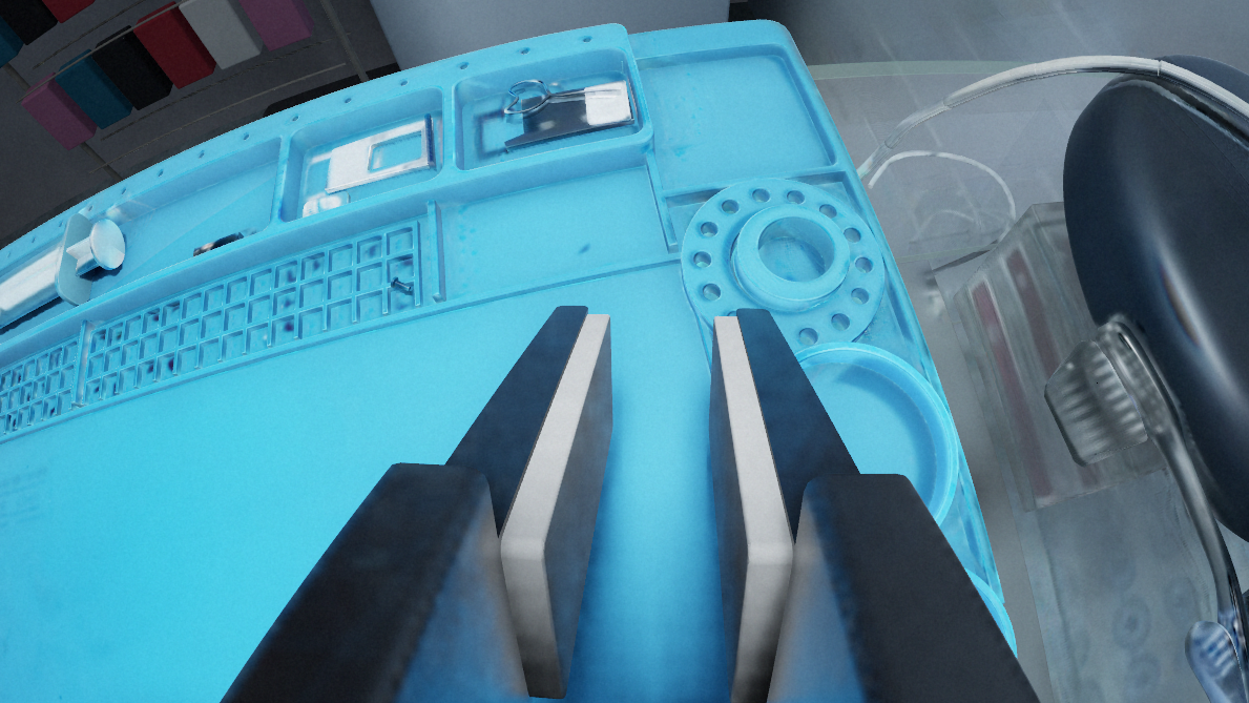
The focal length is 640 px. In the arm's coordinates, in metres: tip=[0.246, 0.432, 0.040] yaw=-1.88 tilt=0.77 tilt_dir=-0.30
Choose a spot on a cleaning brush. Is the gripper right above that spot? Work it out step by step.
Cleaning brush: at (1108, 420)
Where the gripper would land: (663, 424)
Gap right in the picture ≈ 0.087 m
Gap up in the picture ≈ 0.000 m
Picture right, in the arm's axes = (cos(yaw), sin(yaw)) = (cos(-1.88), sin(-1.88)) = (-0.304, -0.953)
Picture up, in the arm's axes = (-sin(yaw), cos(yaw)) = (0.953, -0.304)
Move = gap right · picture right + gap up · picture up = 0.087 · (-0.304, -0.953) + 0.000 · (0.953, -0.304) = (-0.026, -0.083) m
Target = tip + move = (0.246, 0.432) + (-0.026, -0.083) = (0.220, 0.349) m
Distance to move = √((-0.026)² + (-0.083)²) = 0.087 m
Lined up (within 0.02 m)? 0.087 ≥ 0.02, so no
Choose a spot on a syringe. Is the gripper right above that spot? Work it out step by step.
Syringe: at (69, 254)
Where the gripper would land: (663, 424)
Gap right in the picture ≈ -0.161 m
Gap up in the picture ≈ 0.039 m
Picture right, in the arm's axes = (cos(yaw), sin(yaw)) = (cos(-1.88), sin(-1.88)) = (-0.304, -0.953)
Picture up, in the arm's axes = (-sin(yaw), cos(yaw)) = (0.953, -0.304)
Move = gap right · picture right + gap up · picture up = -0.161 · (-0.304, -0.953) + 0.039 · (0.953, -0.304) = (0.086, 0.142) m
Target = tip + move = (0.246, 0.432) + (0.086, 0.142) = (0.332, 0.574) m
Distance to move = √(0.086² + 0.142²) = 0.166 m
Lined up (within 0.02 m)? 0.166 ≥ 0.02, so no
